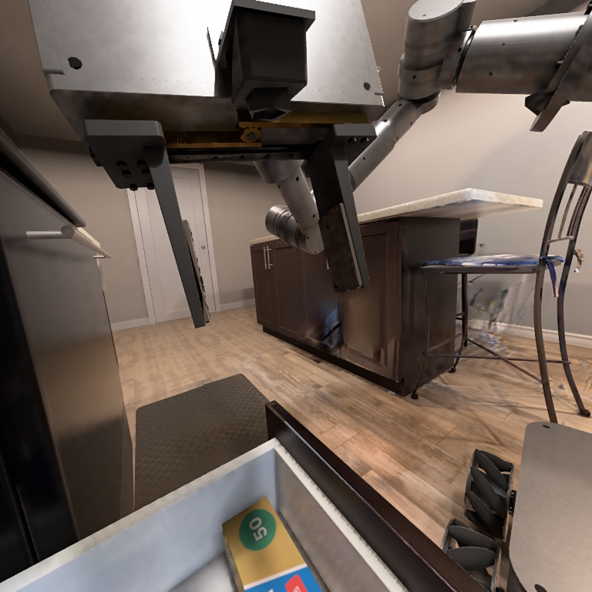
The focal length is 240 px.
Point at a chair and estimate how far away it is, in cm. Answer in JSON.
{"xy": [587, 155], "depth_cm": 70.8}
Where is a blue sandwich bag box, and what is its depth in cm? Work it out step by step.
Position in the image: (254, 563)
Edges: (234, 578), (294, 543)
Apparent span = sqrt((294 - 234)**2 + (578 - 543)**2) = 69 px
Real span ~ 7.4 cm
Depth = focal length * real span / apparent span = 240 * 7.4 / 69 = 25.7 cm
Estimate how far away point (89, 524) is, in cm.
29.9
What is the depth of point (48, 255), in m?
0.329
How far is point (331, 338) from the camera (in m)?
1.527
